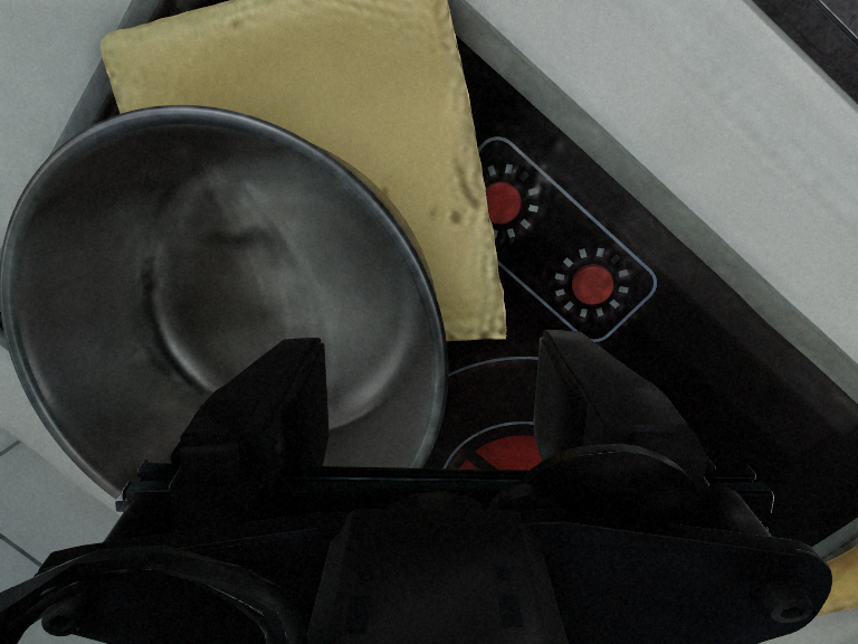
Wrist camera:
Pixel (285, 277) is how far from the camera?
7.8 inches
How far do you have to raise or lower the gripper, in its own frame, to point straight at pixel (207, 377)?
1.1 inches down
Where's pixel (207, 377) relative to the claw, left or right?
left
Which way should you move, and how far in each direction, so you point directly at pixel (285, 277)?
1.8 inches left and 0.3 inches up
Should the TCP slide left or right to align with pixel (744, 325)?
right
